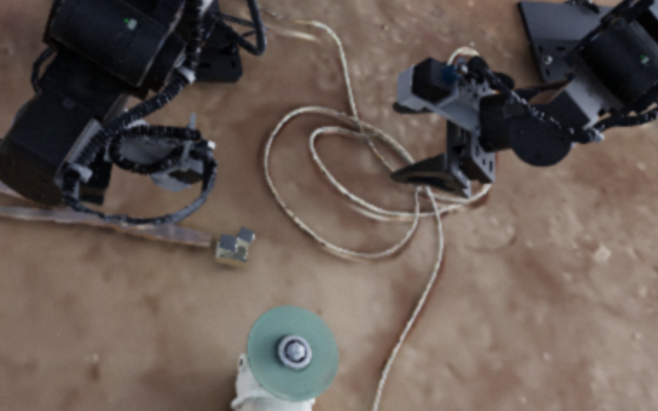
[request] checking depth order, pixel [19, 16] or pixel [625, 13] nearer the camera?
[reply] pixel [625, 13]
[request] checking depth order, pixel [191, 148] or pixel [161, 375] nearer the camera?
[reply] pixel [191, 148]
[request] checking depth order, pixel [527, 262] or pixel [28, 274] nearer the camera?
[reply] pixel [28, 274]
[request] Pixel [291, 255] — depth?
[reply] approximately 104.1 cm
